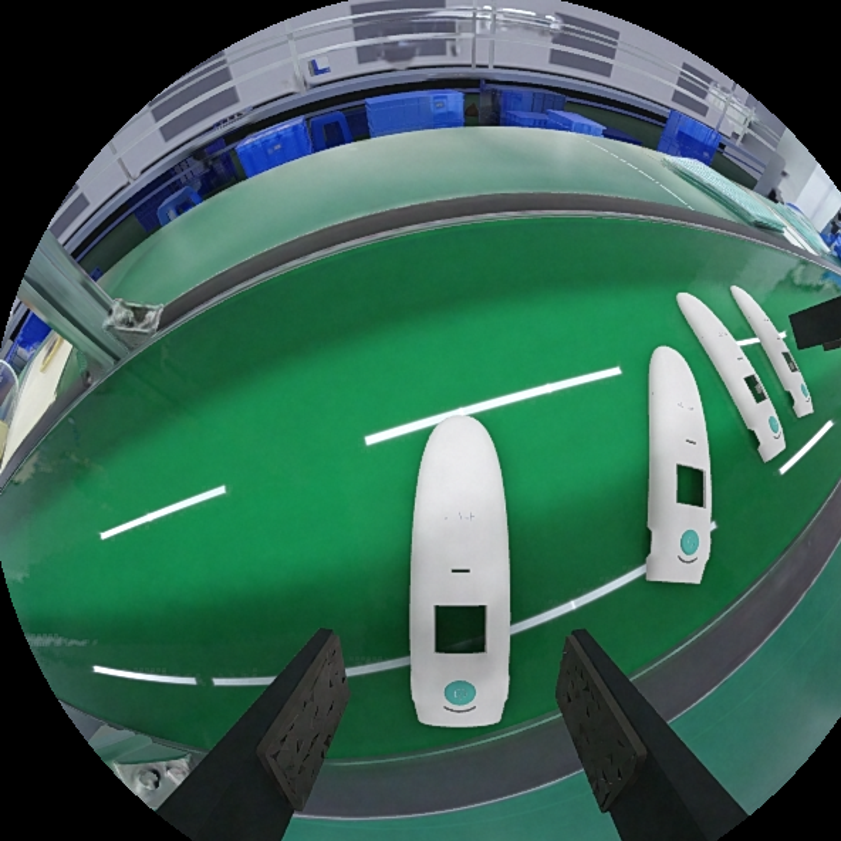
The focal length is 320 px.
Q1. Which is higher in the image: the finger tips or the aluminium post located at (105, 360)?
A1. The aluminium post located at (105, 360)

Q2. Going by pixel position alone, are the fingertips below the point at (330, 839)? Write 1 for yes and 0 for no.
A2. 0

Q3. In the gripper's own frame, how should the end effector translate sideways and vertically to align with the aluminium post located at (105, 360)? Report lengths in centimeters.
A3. 31.1 cm to the left, 14.5 cm up

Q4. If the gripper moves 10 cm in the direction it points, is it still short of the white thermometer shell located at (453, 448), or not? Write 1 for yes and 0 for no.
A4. 0

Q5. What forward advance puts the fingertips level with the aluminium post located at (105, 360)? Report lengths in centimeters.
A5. 8.3 cm

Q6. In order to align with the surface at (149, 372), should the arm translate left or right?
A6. Left

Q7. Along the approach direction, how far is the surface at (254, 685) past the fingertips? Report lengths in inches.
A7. 1.1 in

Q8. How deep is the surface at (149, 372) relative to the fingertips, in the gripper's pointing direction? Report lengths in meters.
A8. 0.091 m

